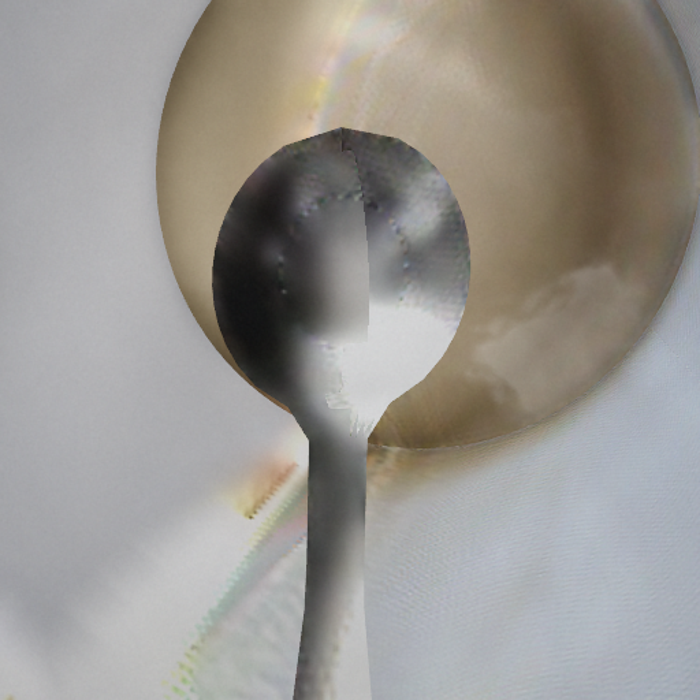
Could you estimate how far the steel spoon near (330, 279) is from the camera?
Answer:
13 centimetres.
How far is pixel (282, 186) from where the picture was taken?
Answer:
14 centimetres.
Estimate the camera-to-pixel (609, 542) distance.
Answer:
19 centimetres.
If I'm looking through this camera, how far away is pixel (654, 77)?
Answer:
22 centimetres.
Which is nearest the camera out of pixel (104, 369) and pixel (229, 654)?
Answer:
Pixel (229, 654).
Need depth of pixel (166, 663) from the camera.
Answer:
16 centimetres.
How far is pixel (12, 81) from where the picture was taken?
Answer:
14 centimetres.
